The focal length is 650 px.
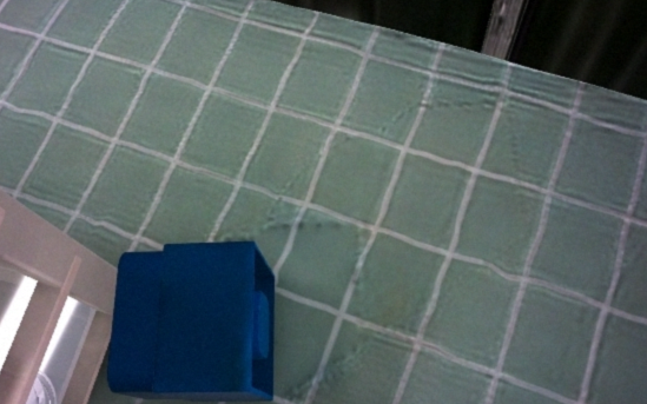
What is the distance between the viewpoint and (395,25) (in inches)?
32.67

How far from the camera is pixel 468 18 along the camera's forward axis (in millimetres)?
761

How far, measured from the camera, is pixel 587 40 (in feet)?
2.203

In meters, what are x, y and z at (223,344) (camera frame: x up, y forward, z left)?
(-0.057, 0.263, 0.040)

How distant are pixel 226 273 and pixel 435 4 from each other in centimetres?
57.8

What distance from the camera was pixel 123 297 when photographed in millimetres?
274

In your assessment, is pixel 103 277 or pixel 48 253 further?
pixel 103 277

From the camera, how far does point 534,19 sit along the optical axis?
2.279 feet

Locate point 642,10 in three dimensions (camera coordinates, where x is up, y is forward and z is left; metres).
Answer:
(0.174, 0.595, -0.289)

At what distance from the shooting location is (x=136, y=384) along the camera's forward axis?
0.264 meters

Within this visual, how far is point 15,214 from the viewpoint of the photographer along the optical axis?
230 millimetres

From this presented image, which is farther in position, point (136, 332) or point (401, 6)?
point (401, 6)

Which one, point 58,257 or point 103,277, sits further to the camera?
point 103,277

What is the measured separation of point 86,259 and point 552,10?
55.4cm

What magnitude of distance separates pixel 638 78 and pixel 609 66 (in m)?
0.030

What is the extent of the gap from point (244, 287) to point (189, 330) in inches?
1.11

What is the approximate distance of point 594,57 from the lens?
68.6 cm
